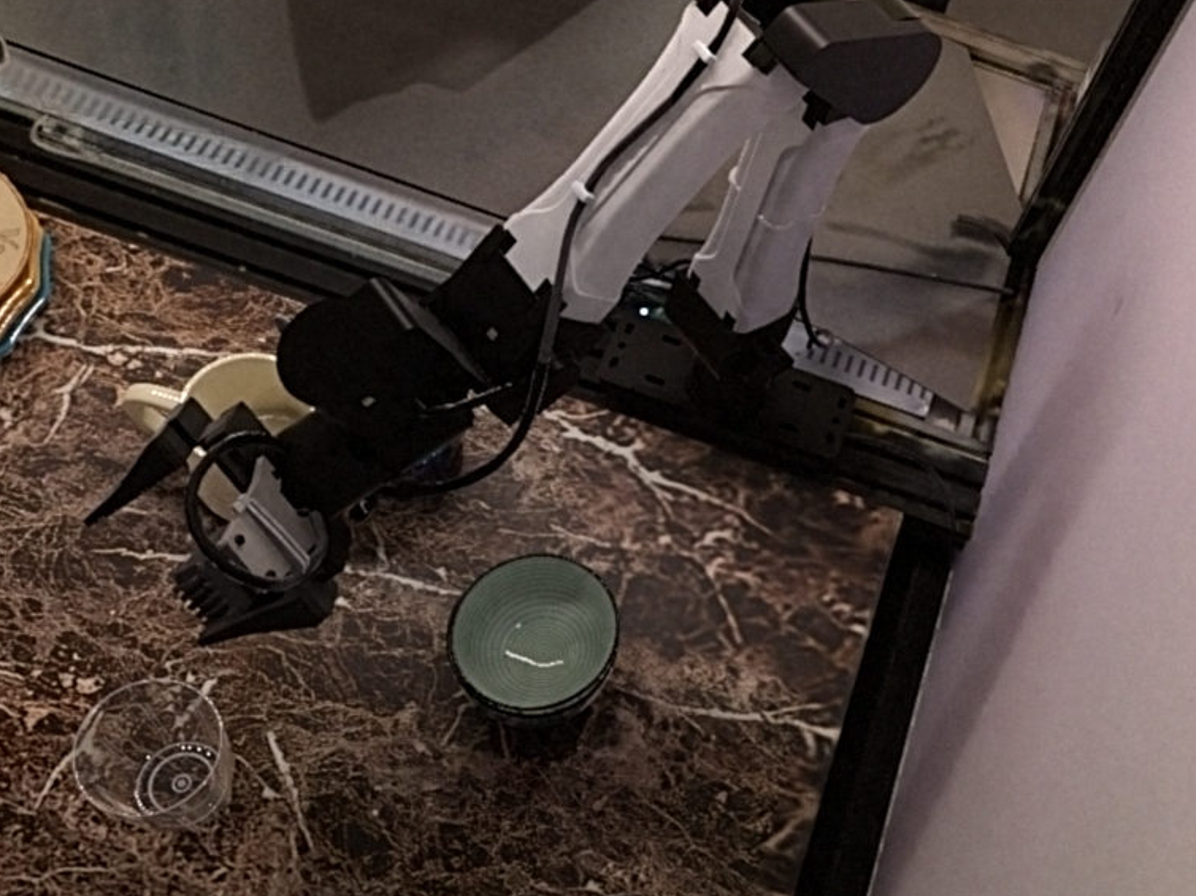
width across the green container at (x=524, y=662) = 112 millimeters
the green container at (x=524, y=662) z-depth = 903 millimeters
